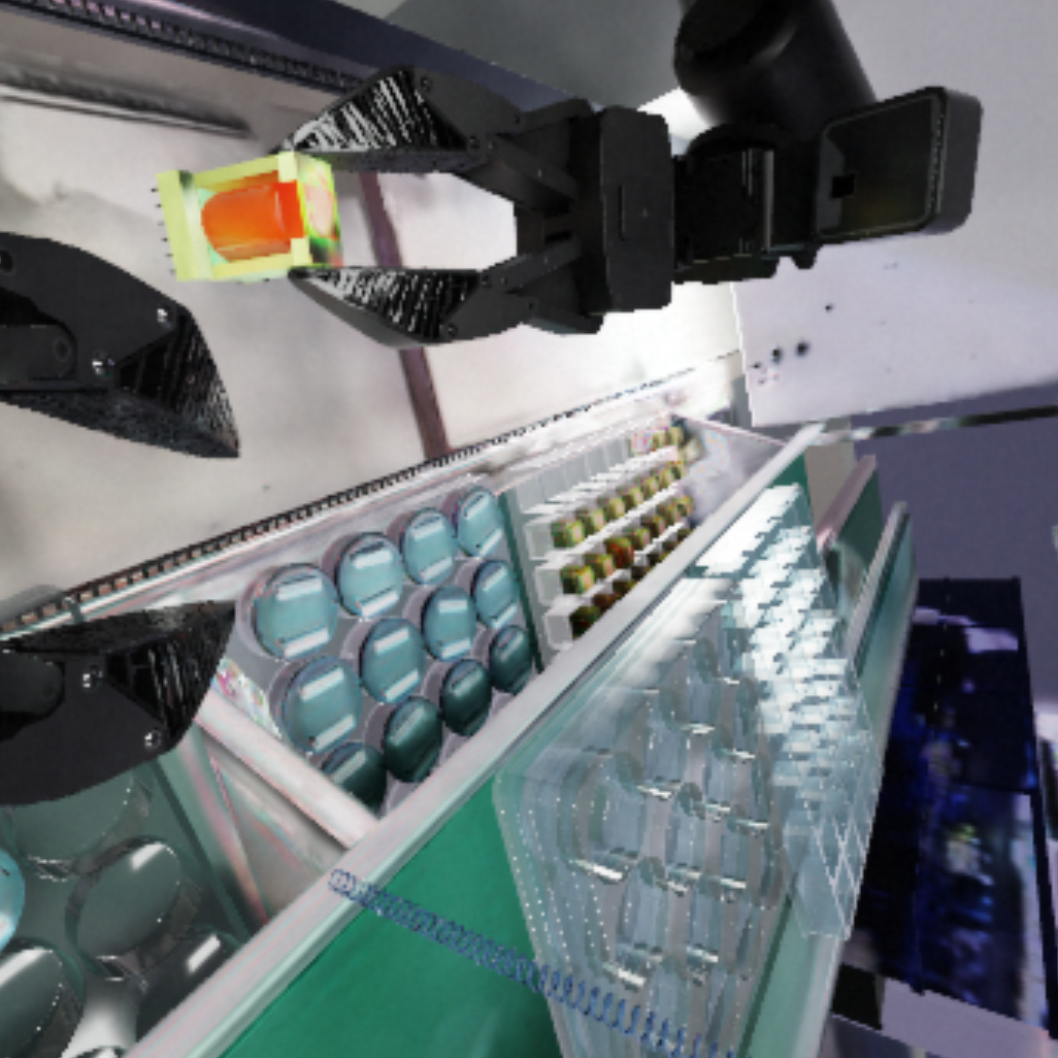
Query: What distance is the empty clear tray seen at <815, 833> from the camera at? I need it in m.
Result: approximately 0.536 metres
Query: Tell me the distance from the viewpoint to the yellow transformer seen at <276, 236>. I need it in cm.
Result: approximately 20.4 centimetres
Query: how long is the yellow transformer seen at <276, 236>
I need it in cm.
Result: approximately 5.5 centimetres
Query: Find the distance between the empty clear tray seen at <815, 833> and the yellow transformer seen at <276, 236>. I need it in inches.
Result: approximately 23.2 inches
